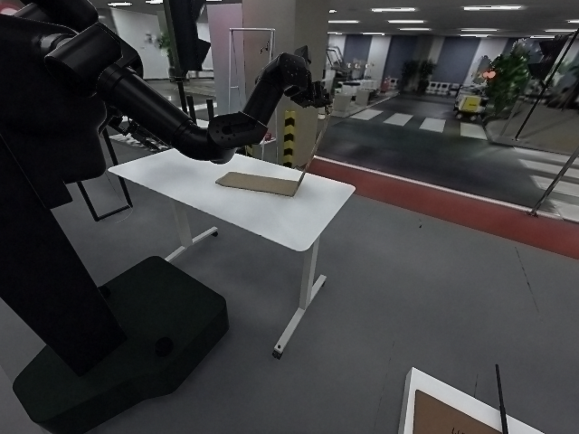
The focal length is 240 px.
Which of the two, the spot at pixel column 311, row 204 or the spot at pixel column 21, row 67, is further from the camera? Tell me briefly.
Looks like the spot at pixel column 311, row 204.
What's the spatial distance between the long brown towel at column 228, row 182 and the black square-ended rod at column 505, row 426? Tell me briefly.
Looks like 5.2 feet.
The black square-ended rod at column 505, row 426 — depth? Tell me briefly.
Looks like 3.2 feet.
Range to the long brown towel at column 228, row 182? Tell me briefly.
I'd estimate 3.9 feet.
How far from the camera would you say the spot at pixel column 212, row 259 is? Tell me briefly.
Estimated at 6.1 feet.
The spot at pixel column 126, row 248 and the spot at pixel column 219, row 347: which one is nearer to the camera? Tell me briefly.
That would be the spot at pixel column 219, row 347.
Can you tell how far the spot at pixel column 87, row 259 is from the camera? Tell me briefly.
Somewhere near 5.9 feet.
